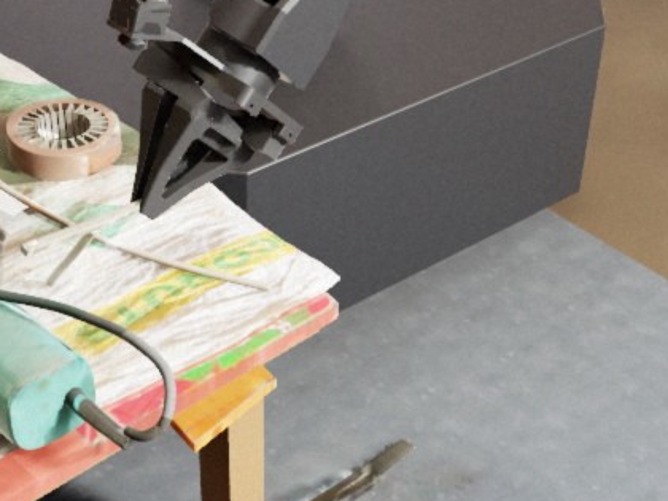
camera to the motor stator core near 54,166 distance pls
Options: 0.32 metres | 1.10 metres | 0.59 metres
1.10 metres
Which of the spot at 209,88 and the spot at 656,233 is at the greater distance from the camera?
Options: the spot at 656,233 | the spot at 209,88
the spot at 656,233
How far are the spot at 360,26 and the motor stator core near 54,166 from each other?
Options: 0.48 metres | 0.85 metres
0.48 metres
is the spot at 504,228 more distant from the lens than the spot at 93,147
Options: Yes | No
Yes
